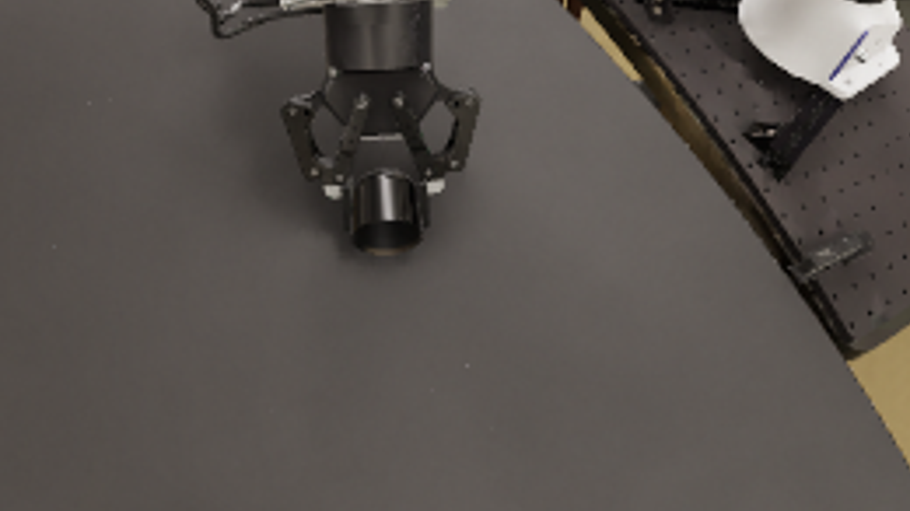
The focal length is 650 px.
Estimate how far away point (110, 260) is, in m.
0.484
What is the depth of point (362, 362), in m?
0.467
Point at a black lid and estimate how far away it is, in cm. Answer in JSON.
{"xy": [397, 232], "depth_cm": 50.4}
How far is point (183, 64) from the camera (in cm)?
57.7
